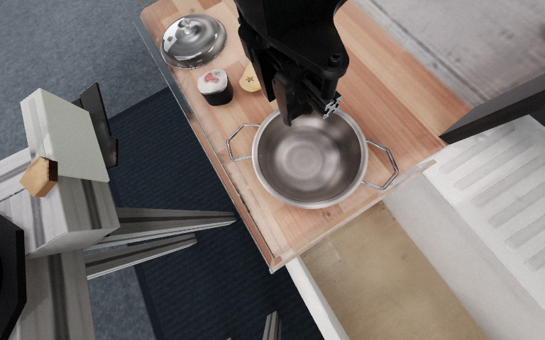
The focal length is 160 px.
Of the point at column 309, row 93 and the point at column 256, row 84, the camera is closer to the point at column 309, row 93.
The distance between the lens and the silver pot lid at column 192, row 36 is 19.8 cm.
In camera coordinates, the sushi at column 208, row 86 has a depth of 16.8 cm.
